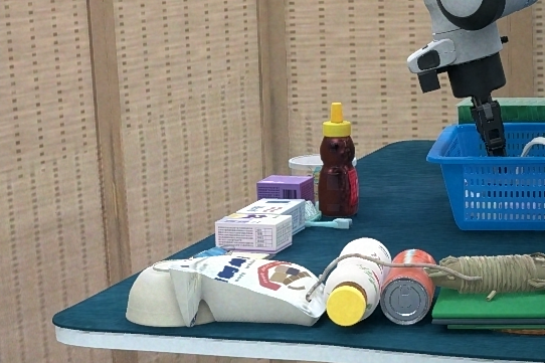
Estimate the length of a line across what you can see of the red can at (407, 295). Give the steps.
Real span ≈ 6.4 cm
Opposite edges: (407, 267), (407, 324)
Span in pixels = 324 - 267 = 57 px
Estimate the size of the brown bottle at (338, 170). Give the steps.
Real span ≈ 11.5 cm
Opposite edges: (338, 136), (338, 216)
Span in pixels = 216 - 136 = 80 px
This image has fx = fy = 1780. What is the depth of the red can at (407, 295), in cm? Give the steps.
Depth = focal length * real span / span in pixels = 1780 * 6.4 / 57 = 199.9 cm
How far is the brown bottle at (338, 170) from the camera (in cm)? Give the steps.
Depth = focal length * real span / span in pixels = 1780 * 11.5 / 80 = 255.9 cm
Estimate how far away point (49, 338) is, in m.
3.143
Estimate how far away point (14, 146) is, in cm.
304.3
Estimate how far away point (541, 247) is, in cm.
228.2
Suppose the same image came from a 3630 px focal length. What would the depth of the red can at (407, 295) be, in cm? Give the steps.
Depth = focal length * real span / span in pixels = 3630 * 6.4 / 57 = 407.6 cm
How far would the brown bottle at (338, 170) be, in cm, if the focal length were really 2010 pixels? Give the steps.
Depth = focal length * real span / span in pixels = 2010 * 11.5 / 80 = 288.9 cm
